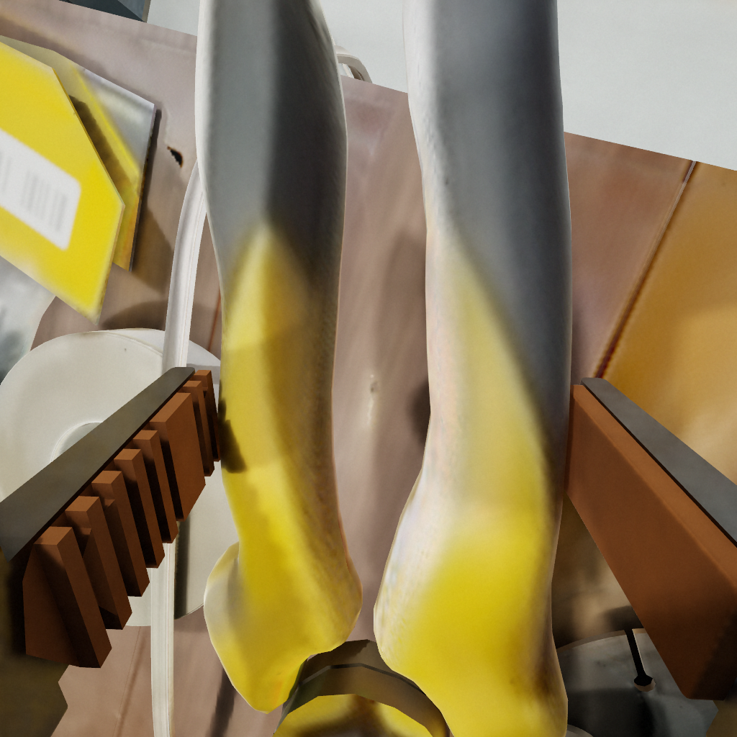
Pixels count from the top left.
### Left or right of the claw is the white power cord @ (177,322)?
Left.

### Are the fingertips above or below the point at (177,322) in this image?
Below.

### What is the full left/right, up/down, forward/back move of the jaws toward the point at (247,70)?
Left by 19 mm, up by 50 mm, forward by 6 mm.

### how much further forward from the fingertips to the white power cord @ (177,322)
46 mm.

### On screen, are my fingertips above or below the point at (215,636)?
Above.

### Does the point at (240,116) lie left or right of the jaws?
Left.

